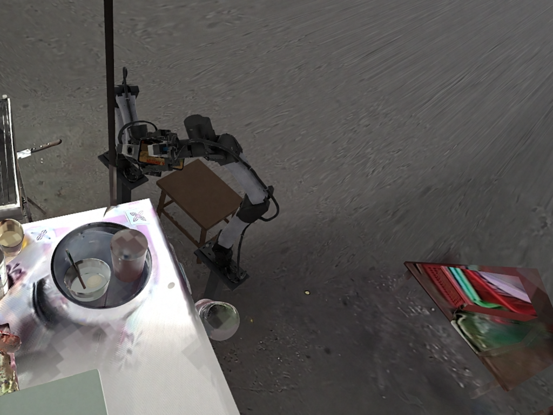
**How far does the camera sit from the red basket near (x=489, y=289)? Give it in m.**
About 2.14 m.

**How far away does the wooden stool near (x=187, y=191) sit from the point where this was shot? Give it in m.**
About 2.06 m.

**Estimate the distance between the camera and the knife near (x=36, y=149). Give it in m.**
About 1.83 m.

**The surface at (x=223, y=242) or the brown drink glass near (x=129, y=247): which one is nearer the camera?**
The brown drink glass near (x=129, y=247).

**From the camera, how far is the surface at (x=463, y=329)? Give it in m.**
About 2.04 m.

